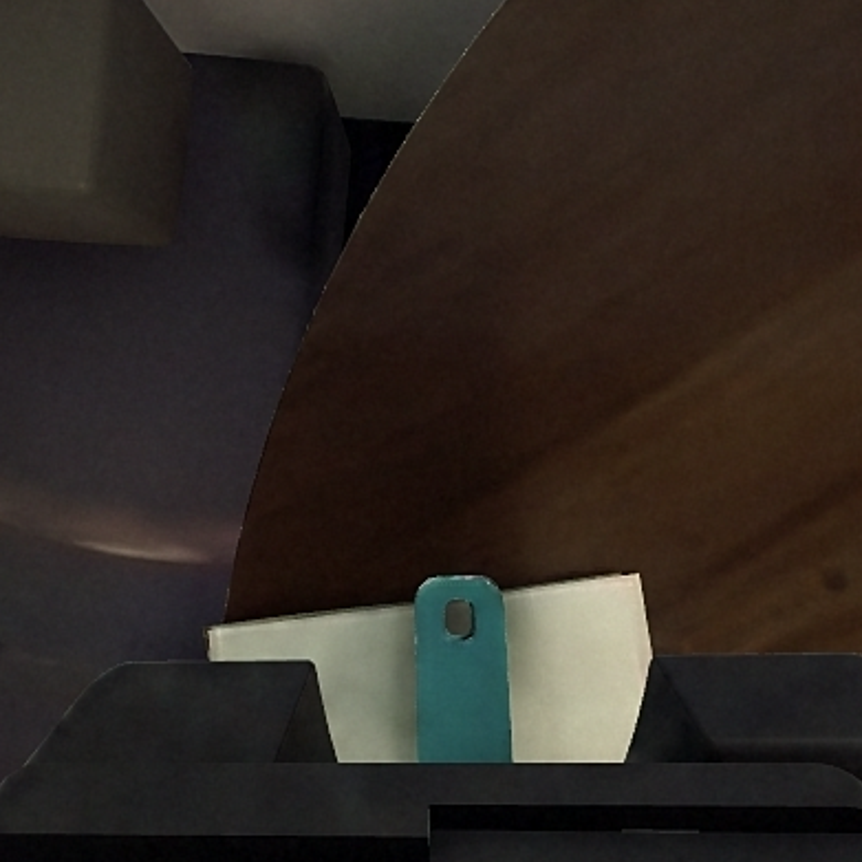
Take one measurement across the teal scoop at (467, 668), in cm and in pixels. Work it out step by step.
True span ≈ 2.1 cm
Endpoints: (416, 670), (506, 668)
Span in pixels = √((506 - 416)² + (670 - 668)²) = 90 px
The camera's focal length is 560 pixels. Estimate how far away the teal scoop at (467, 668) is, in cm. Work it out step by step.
Distance = focal length · true span / span in pixels = 560 · 2.1 / 90 = 13.1 cm
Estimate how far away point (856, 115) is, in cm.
15.3
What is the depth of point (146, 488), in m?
0.84
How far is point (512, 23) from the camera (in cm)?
15.5
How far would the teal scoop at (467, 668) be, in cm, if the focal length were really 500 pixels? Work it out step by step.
Distance = focal length · true span / span in pixels = 500 · 2.1 / 90 = 11.7 cm
